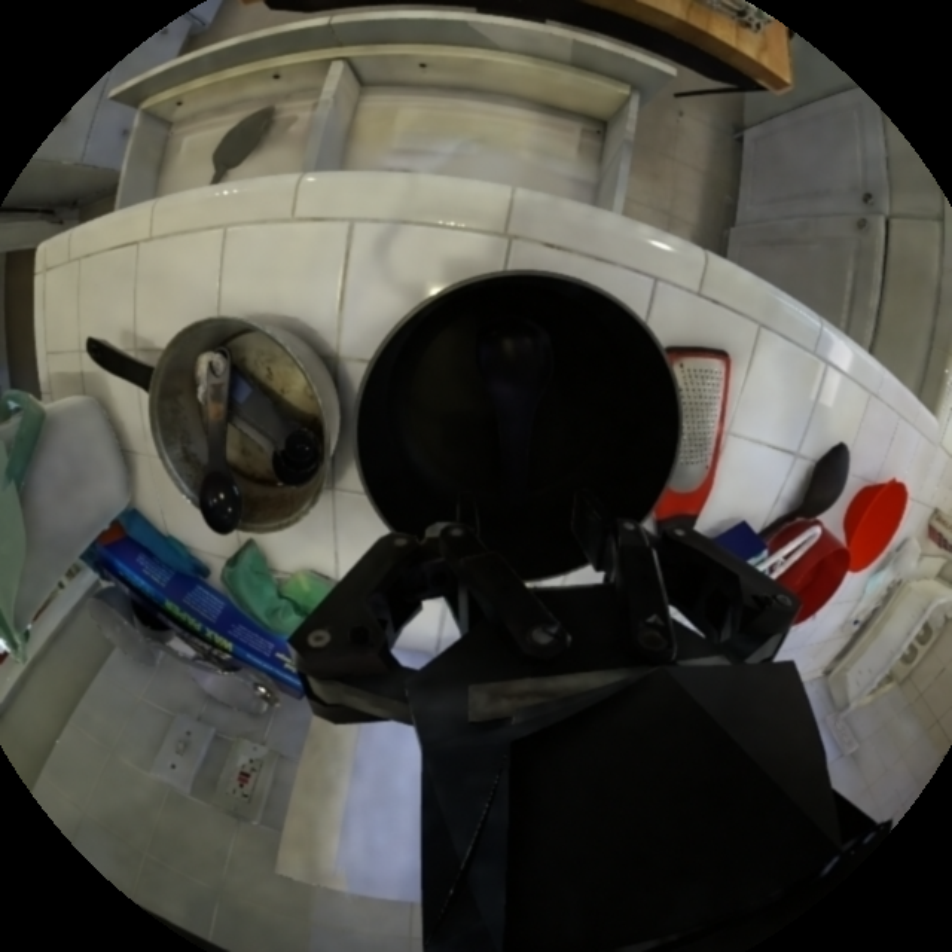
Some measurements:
Question: gripper to the green cloth at pixel (243, 571): go left or go right?
Answer: left

Question: Work out where to send the fingers, relative to themselves, to reach the point at (327, 387).
Answer: 4.8 inches left, then 1.8 inches up, then 3.9 inches forward

Question: Would a 6 inches advance of the TCP along its approach vector fall short of the green cloth at pixel (243, 571)?
Answer: no

Question: How long is a straight line from the fingertips to the point at (162, 372)?
Answer: about 10.6 inches

